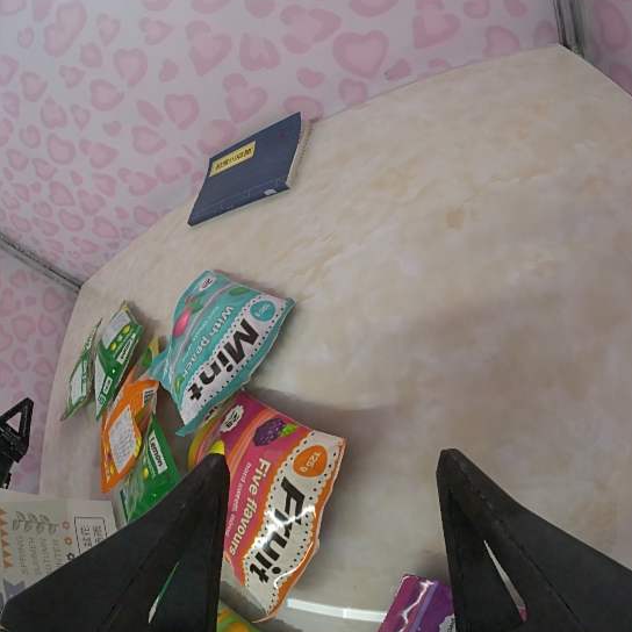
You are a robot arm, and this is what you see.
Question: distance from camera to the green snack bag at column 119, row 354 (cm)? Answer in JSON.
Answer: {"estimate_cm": 35.4}

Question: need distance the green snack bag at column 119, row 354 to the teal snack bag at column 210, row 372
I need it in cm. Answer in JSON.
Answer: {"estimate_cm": 20.4}

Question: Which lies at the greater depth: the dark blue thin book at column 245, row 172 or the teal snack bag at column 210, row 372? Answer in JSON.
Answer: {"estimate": "dark blue thin book"}

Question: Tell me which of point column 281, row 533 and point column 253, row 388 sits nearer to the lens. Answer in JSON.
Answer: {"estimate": "point column 281, row 533"}

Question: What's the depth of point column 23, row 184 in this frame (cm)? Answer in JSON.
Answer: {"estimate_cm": 44.9}

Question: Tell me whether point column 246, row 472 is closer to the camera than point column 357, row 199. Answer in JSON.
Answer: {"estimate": true}

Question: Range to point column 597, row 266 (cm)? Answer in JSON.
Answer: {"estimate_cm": 14.7}

